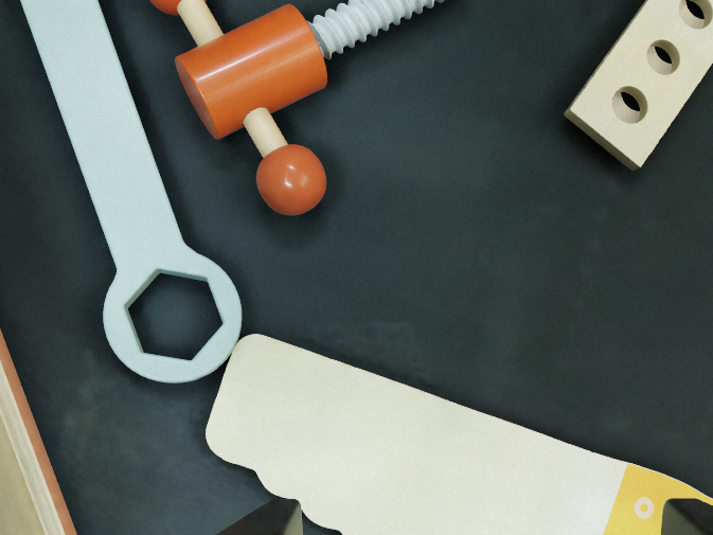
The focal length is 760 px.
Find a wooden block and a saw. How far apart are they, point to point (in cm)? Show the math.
Wooden block: pixel (592, 113), depth: about 23.7 cm
Saw: pixel (532, 511), depth: about 22.9 cm
Gap across the image: about 12.4 cm
Depth gap = 23.7 - 22.9 = 0.8 cm
Total distance = sqrt(gap across the image^2 + depth gap^2) = sqrt(12.4^2 + 0.8^2) = 12.4 cm
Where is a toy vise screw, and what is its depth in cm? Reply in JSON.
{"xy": [247, 96], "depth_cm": 20.7}
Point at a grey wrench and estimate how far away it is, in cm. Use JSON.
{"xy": [103, 140], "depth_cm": 21.0}
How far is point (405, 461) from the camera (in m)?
0.223
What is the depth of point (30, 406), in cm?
21.1
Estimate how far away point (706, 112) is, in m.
0.256
